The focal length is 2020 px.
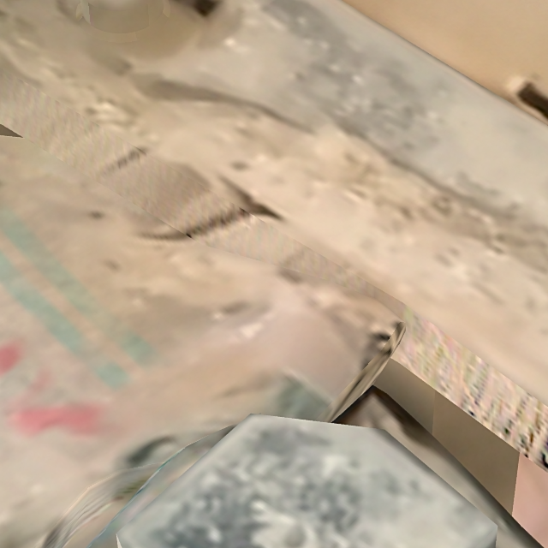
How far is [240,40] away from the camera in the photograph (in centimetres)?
62.8

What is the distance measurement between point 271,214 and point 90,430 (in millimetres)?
80

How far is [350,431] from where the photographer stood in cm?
50.2

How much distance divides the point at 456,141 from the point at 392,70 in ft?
0.118

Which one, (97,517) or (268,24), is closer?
(97,517)

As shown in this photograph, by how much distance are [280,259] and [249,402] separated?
1.96 inches

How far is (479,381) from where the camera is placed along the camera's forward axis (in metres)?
0.546

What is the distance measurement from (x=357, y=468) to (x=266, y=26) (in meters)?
0.187

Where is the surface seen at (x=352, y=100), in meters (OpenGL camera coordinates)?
(0.024, 0.052, -0.608)

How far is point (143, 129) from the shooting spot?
601 millimetres

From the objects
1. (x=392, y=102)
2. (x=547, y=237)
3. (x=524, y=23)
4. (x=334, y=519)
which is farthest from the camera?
(x=524, y=23)

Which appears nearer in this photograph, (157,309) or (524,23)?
(157,309)

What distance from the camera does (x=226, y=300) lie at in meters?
0.584

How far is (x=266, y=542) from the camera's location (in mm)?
480

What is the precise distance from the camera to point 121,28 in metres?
0.626

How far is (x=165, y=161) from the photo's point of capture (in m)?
0.592

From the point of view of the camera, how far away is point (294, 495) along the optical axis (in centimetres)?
49.0

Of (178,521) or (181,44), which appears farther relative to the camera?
(181,44)

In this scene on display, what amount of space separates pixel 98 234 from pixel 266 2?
91 mm

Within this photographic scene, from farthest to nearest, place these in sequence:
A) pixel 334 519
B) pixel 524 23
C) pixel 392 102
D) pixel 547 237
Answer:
1. pixel 524 23
2. pixel 392 102
3. pixel 547 237
4. pixel 334 519

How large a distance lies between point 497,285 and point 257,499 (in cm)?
10.8

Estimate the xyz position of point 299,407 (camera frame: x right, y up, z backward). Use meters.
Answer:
(0.007, -0.036, -0.543)

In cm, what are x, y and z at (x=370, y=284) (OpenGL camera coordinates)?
(2.7, -0.3, -55.9)
